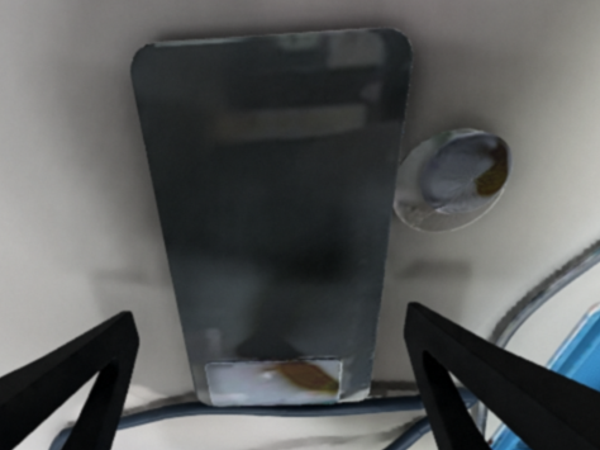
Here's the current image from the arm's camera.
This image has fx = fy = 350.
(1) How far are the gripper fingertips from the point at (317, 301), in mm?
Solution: 21 millimetres
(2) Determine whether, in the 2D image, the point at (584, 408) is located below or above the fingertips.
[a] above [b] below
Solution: b
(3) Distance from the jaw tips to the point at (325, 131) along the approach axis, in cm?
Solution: 1.0 centimetres
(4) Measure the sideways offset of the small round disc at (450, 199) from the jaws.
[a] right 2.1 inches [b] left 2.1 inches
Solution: a
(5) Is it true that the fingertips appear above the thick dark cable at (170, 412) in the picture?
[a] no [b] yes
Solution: b
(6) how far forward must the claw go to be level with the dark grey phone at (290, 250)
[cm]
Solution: 1.1 centimetres
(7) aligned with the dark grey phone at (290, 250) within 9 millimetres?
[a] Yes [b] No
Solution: b
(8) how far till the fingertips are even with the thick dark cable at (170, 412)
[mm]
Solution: 14 millimetres
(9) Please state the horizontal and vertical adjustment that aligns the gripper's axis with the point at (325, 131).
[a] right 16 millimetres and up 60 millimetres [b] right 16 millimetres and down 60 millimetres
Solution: a
